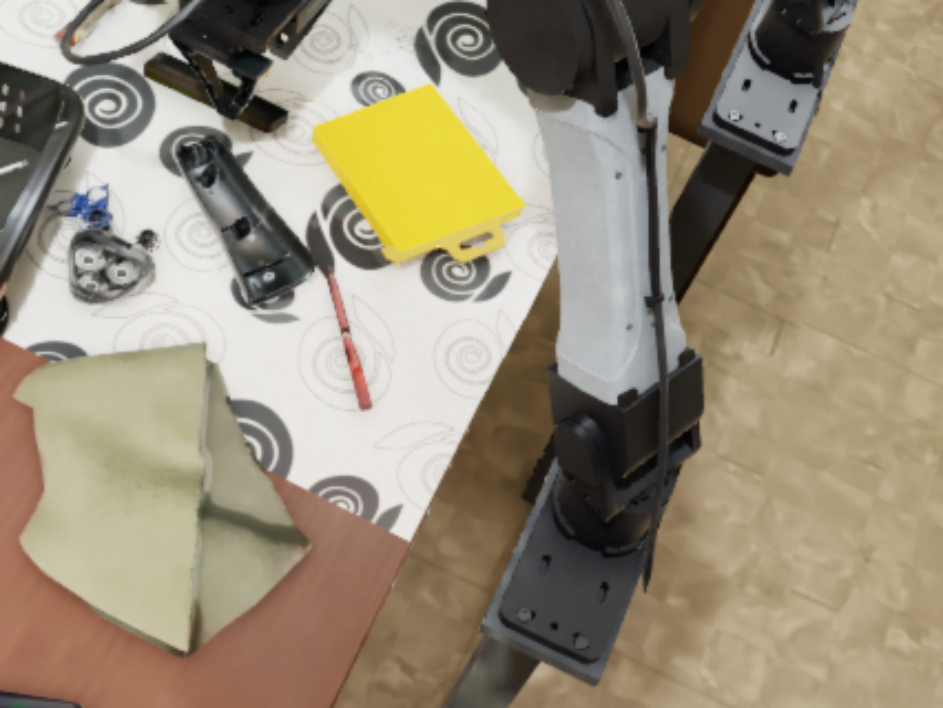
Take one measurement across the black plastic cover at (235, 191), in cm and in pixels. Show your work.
Physical size ~ 12.6 cm
Endpoints: (206, 135), (287, 291)
Apparent size = sqrt((287 - 206)**2 + (291 - 135)**2) = 176 px
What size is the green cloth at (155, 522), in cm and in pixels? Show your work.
Physical size ~ 20.2 cm
Endpoints: (69, 358), (214, 635)
Apparent size = sqrt((214 - 69)**2 + (635 - 358)**2) = 313 px
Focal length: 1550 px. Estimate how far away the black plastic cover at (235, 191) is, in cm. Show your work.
Depth = focal length * physical size / apparent size = 1550 * 12.6 / 176 = 111.0 cm
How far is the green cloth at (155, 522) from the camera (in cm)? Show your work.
Depth = focal length * physical size / apparent size = 1550 * 20.2 / 313 = 100.0 cm
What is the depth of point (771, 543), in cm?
197.8
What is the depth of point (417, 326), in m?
1.06
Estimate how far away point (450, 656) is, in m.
1.81
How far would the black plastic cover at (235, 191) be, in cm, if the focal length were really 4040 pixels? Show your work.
Depth = focal length * physical size / apparent size = 4040 * 12.6 / 176 = 289.2 cm
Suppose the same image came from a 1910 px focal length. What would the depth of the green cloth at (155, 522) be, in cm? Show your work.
Depth = focal length * physical size / apparent size = 1910 * 20.2 / 313 = 123.3 cm
